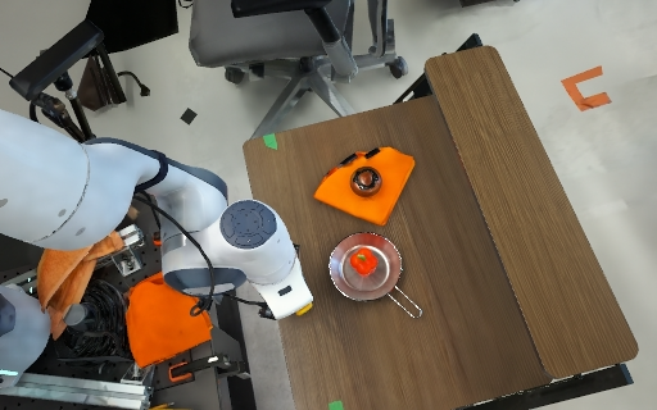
(1) Find the real distance, not the image one, between the clamp seen at (238, 367) and the black cable coil seen at (117, 332).
A. 90 millimeters B. 232 millimeters C. 145 millimeters D. 56 millimeters
Solution: B. 232 millimeters
(2) How far into the scene is the grey office chair seen at (307, 35), counting from the camera?
A. 1621 millimeters B. 799 millimeters
Solution: A. 1621 millimeters
(3) what is distance of the silver pan seen at (384, 255) to the camera
A. 1660 millimeters B. 2651 millimeters C. 1040 millimeters
Solution: C. 1040 millimeters
(4) How much distance separates the camera from the spot at pixel (637, 115)?
A. 3236 millimeters B. 5441 millimeters C. 1924 millimeters
Solution: C. 1924 millimeters
(5) Between the orange folded cloth seen at (386, 163) and the silver pan seen at (384, 255), what's the distance?
A. 196 millimeters B. 72 millimeters C. 119 millimeters
Solution: A. 196 millimeters
(6) Please tell me the depth of the grey cylinder seen at (85, 322) as seen from the camera.
A. 681 millimeters B. 486 millimeters C. 955 millimeters D. 347 millimeters
Solution: C. 955 millimeters
(7) depth check: the spot at pixel (175, 37) vs the black cable coil seen at (117, 332), which is farther
A. the black cable coil seen at (117, 332) B. the spot at pixel (175, 37)
Solution: B. the spot at pixel (175, 37)
